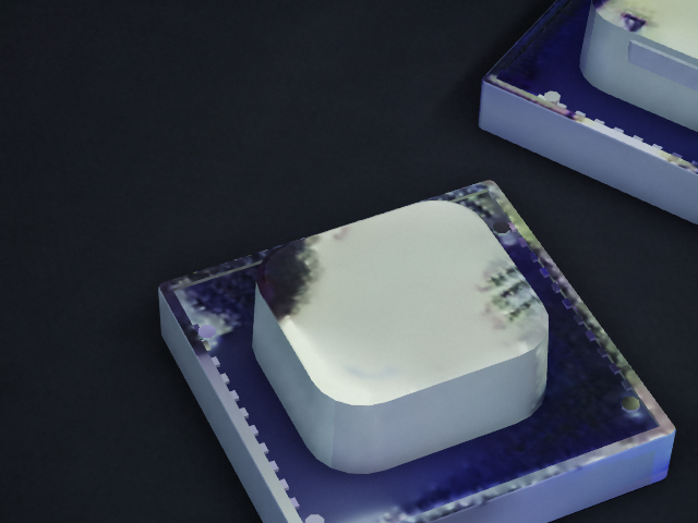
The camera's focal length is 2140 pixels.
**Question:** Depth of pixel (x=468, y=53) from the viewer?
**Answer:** 57.3 centimetres

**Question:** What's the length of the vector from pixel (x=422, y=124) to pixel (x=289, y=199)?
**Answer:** 4.4 centimetres

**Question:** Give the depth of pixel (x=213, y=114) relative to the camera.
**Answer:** 55.4 centimetres

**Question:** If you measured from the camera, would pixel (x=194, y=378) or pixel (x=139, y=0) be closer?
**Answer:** Pixel (x=194, y=378)

